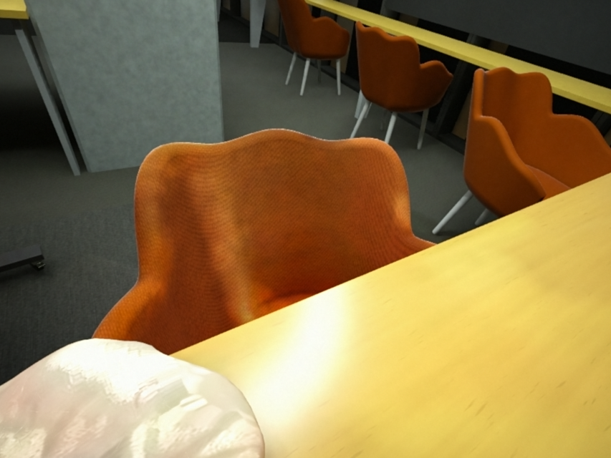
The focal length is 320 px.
<question>Quick one: depth of the chair at (501, 174)? Give it in cm. Use a full sentence.</question>
<answer>The distance from the camera to the chair at (501, 174) comes out to 117.0 centimeters.</answer>
<question>Quick one: depth of the spot at pixel (440, 247)? Give it in cm. Use a full sentence.</question>
<answer>The distance from the camera to the spot at pixel (440, 247) comes out to 48.8 centimeters.</answer>
<question>Quick one: depth of the spot at pixel (23, 449)? Give it in cm. Use a full sentence.</question>
<answer>The distance from the camera to the spot at pixel (23, 449) comes out to 22.5 centimeters.</answer>
<question>Quick one: depth of the spot at pixel (268, 418)? Give it in cm. Use a full sentence.</question>
<answer>The distance from the camera to the spot at pixel (268, 418) comes out to 28.4 centimeters.</answer>
<question>Quick one: depth of the spot at pixel (574, 205)? Give it in cm. Use a full sentence.</question>
<answer>The distance from the camera to the spot at pixel (574, 205) comes out to 63.7 centimeters.</answer>
<question>Quick one: depth of the spot at pixel (602, 425)? Give it in cm. Use a full sentence.</question>
<answer>The distance from the camera to the spot at pixel (602, 425) comes out to 30.5 centimeters.</answer>
<question>For this image, determine the depth of the spot at pixel (377, 449). Give it in cm. Use a full sentence.</question>
<answer>The spot at pixel (377, 449) sits 27.3 centimeters from the camera.</answer>
